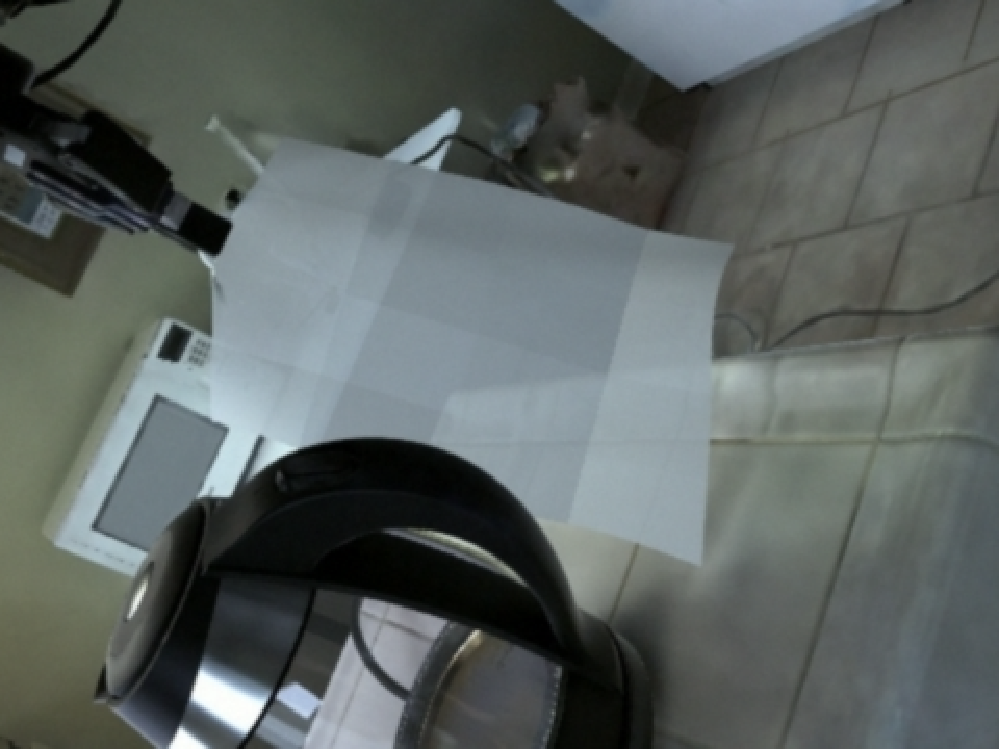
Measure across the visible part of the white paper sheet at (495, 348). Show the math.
Real span ≈ 28.3 cm
Edge pixels: (212, 276), (711, 403)
Span in pixels = √((711 - 212)² + (403 - 276)²) = 515 px
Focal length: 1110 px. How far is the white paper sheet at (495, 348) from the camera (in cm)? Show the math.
Distance = focal length × real span / span in pixels = 1110 × 28.3 / 515 = 61.0 cm
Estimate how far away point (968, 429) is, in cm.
45.3
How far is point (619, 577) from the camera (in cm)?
62.8
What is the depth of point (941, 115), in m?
2.088
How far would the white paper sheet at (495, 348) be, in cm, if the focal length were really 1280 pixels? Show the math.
Distance = focal length × real span / span in pixels = 1280 × 28.3 / 515 = 70.3 cm
